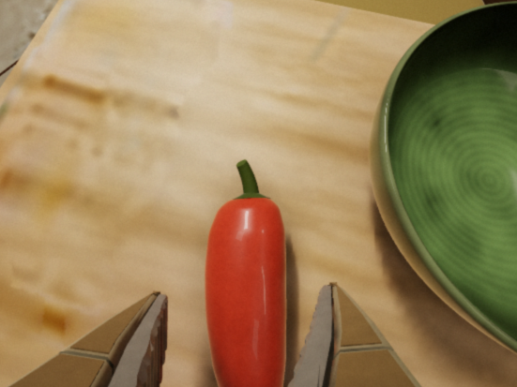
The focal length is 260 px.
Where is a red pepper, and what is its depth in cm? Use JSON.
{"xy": [242, 381], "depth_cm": 11.8}
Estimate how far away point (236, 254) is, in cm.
12.8
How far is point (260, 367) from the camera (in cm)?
11.9
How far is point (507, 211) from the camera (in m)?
0.163
